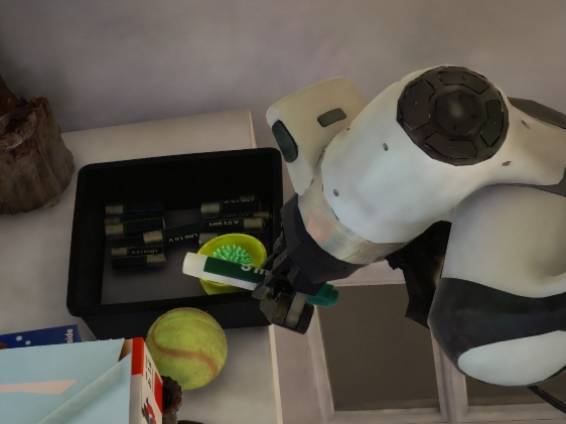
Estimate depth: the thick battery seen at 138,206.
about 1.91 m

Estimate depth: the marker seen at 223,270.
about 1.73 m

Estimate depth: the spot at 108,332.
about 1.82 m

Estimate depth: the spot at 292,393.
about 2.17 m

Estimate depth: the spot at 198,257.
about 1.73 m

